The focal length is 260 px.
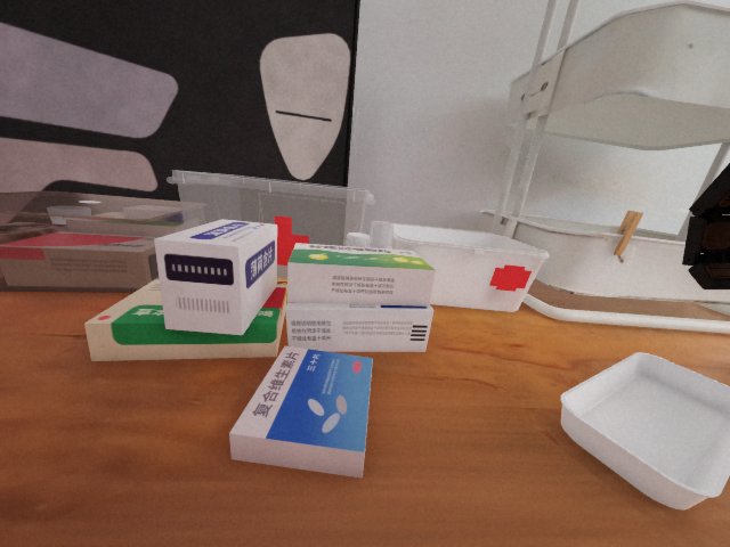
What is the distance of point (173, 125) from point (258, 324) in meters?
0.51

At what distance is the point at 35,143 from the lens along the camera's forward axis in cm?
47.7

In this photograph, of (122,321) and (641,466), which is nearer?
(641,466)

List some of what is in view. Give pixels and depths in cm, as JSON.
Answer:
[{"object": "small white tray", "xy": [653, 445], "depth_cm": 19.6}, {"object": "flat blue medicine box", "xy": [302, 422], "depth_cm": 16.1}]

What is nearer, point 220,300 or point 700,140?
point 220,300

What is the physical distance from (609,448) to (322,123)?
62.2cm

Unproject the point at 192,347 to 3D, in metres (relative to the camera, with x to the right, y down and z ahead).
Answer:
(-0.150, 0.064, 0.229)

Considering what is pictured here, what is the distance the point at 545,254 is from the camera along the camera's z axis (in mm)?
368

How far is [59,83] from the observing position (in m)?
0.47

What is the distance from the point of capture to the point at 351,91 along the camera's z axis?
0.55 metres

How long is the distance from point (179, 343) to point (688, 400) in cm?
46.6

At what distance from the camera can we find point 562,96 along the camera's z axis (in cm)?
40.2

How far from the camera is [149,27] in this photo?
1.573 ft

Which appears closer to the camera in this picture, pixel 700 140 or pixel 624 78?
pixel 624 78

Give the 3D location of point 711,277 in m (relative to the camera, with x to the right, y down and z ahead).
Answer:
(0.302, 0.003, 0.231)

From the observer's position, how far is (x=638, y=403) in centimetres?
23.6

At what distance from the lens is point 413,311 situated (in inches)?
10.36

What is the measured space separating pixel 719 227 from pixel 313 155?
0.57 m
